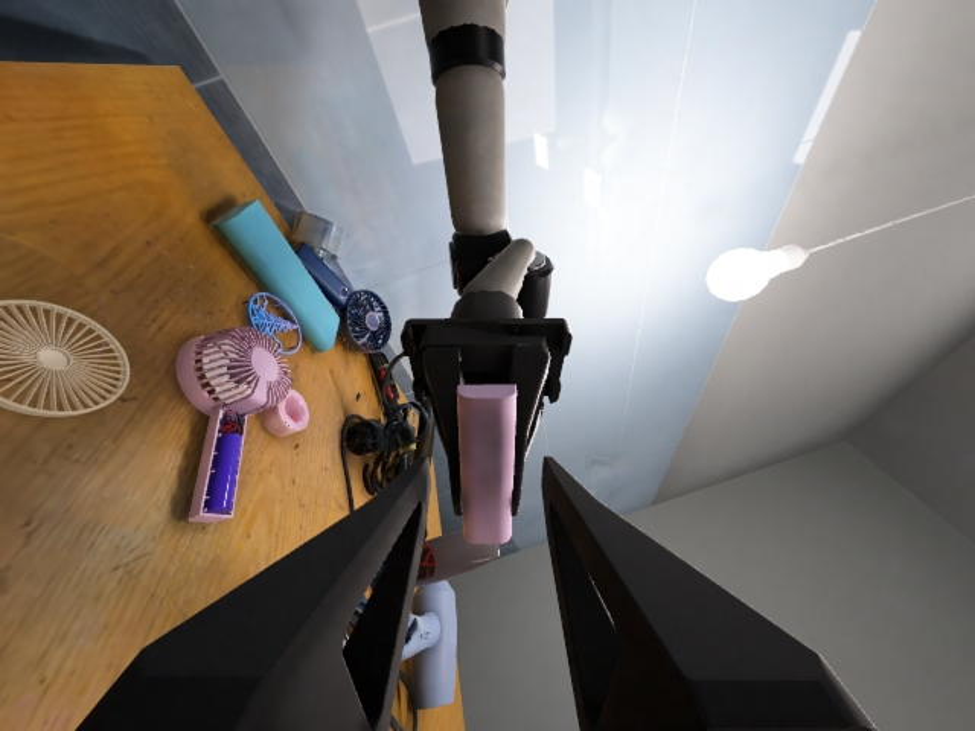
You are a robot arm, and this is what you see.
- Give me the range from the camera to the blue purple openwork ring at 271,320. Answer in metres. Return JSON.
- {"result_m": 0.322}
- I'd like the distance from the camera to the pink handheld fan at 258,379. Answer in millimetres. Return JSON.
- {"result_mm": 239}
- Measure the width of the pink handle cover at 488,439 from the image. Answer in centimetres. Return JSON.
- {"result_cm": 2.2}
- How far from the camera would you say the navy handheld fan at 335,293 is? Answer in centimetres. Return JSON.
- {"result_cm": 45.3}
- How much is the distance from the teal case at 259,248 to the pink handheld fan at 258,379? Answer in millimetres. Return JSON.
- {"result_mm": 163}
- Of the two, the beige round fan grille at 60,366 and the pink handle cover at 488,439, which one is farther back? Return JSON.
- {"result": "beige round fan grille"}
